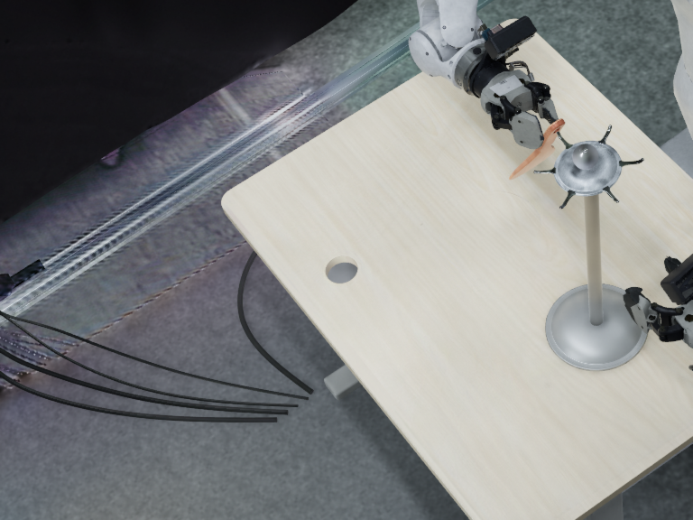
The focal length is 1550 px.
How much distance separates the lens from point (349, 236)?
245.1 centimetres

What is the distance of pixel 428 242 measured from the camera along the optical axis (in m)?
2.420

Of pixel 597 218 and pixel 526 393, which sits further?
pixel 526 393

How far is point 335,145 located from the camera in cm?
256.0

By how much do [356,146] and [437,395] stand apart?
0.492m

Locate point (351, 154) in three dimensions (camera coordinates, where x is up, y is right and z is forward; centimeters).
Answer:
(17.2, 0.8, 254.4)

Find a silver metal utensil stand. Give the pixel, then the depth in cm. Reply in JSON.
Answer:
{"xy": [575, 327], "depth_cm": 227.1}

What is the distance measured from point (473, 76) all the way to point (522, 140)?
12.5 cm

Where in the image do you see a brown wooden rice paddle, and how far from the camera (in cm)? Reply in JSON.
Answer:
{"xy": [549, 136], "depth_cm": 214.9}

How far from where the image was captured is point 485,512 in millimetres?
2149

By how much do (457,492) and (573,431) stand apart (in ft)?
0.608

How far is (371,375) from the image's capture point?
2.303 metres

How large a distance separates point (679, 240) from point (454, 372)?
15.72 inches

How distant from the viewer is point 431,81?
8.538ft

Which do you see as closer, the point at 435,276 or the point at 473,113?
the point at 435,276

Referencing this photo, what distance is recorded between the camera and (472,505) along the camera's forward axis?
84.98 inches

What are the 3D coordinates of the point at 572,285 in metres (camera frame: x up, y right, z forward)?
(-0.039, 0.339, 2.332)

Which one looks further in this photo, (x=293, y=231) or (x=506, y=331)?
(x=293, y=231)

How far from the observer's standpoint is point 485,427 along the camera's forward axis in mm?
2223
